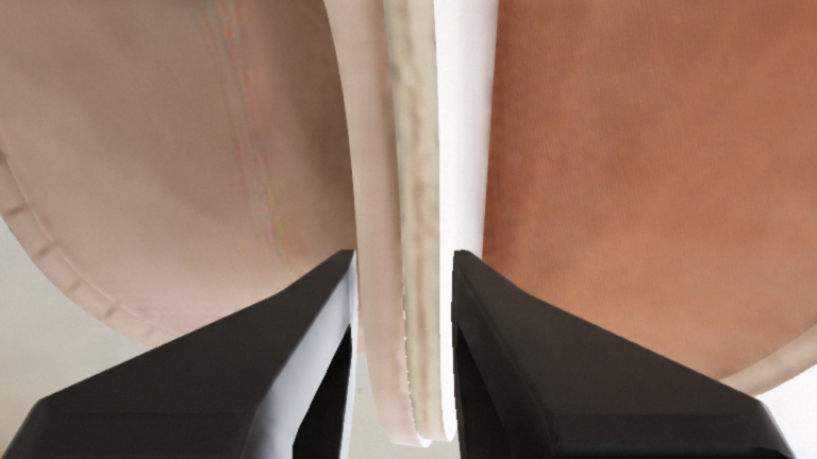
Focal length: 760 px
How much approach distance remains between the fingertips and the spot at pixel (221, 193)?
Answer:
15.8cm
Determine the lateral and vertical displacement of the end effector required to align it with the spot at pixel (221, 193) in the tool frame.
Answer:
7.4cm to the left and 6.4cm down
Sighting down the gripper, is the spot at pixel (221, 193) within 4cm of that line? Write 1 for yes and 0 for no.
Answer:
0
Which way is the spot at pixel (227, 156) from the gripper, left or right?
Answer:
left
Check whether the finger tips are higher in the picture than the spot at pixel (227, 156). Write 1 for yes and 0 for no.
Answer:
0
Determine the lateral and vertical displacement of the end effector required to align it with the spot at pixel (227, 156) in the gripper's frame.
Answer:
7.2cm to the left and 5.0cm down
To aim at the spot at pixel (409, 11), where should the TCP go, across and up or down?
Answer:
0.1cm to the right and 4.6cm up
